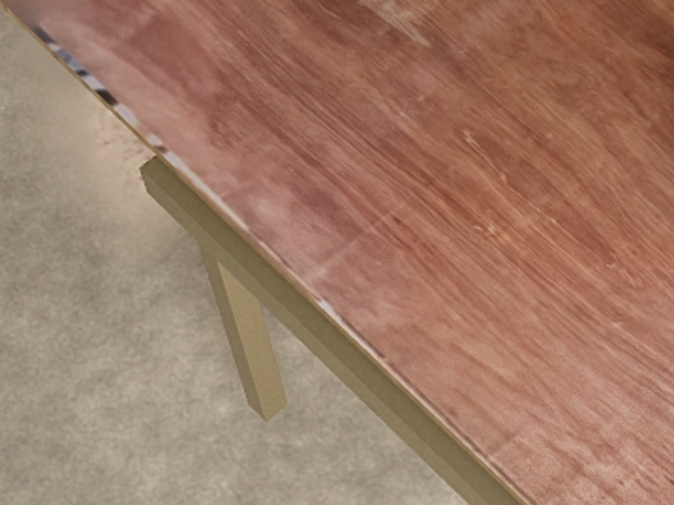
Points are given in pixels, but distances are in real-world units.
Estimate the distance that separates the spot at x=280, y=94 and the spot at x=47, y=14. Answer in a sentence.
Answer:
The vector from the spot at x=280, y=94 to the spot at x=47, y=14 has a length of 0.34 m.
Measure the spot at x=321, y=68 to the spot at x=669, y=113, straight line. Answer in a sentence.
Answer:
The spot at x=669, y=113 lies at a distance from the spot at x=321, y=68 of about 0.45 m.
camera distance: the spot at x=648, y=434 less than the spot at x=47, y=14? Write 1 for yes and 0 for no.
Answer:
1
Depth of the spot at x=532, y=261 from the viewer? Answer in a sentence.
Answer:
In camera coordinates, the spot at x=532, y=261 has a depth of 2.64 m.
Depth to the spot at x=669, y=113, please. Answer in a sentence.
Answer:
The spot at x=669, y=113 sits 2.73 m from the camera.
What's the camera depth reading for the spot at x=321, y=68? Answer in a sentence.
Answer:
The camera is separated from the spot at x=321, y=68 by 2.82 m.
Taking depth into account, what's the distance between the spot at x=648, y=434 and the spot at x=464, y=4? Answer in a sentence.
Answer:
Measured in 3D, the distance from the spot at x=648, y=434 to the spot at x=464, y=4 is 0.66 m.
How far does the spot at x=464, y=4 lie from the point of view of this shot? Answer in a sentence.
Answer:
The distance between the camera and the spot at x=464, y=4 comes out to 2.85 m.
